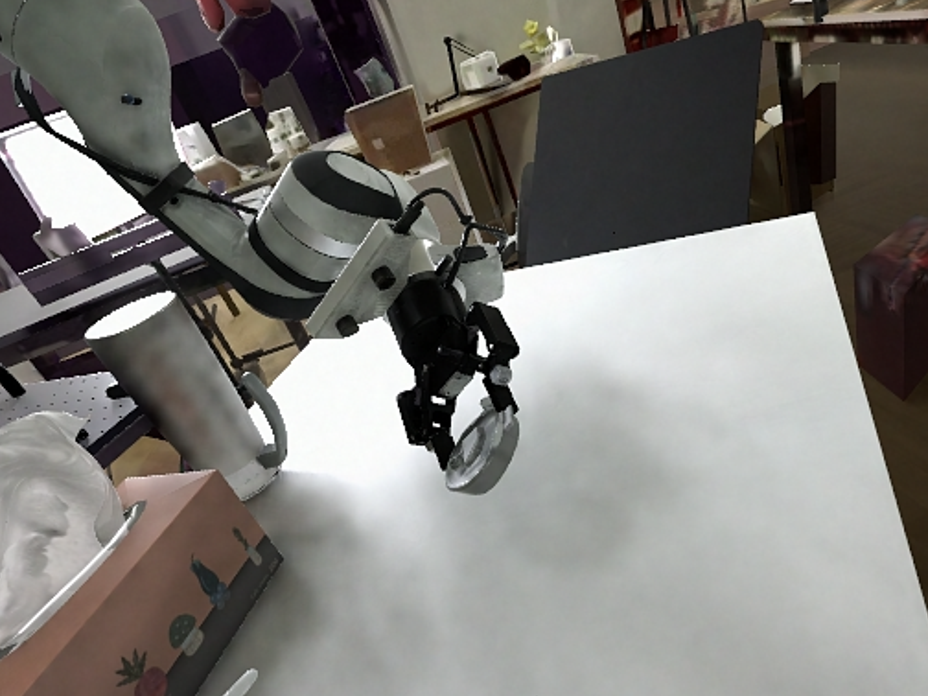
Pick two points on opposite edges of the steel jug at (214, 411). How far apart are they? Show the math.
True size ≈ 24.1 cm
Opposite edges: (121, 308), (274, 478)
Size in pixels = √((274 − 121)² + (478 − 308)²) = 229 px
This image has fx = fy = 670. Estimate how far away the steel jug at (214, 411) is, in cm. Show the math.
Distance = focal length × true size / size in pixels = 670 × 24.1 / 229 = 70.5 cm
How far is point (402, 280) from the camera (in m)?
0.62
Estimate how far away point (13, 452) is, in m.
0.56
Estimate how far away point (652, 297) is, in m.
0.88
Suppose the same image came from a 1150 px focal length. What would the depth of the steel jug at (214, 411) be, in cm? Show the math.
Distance = focal length × true size / size in pixels = 1150 × 24.1 / 229 = 121.0 cm
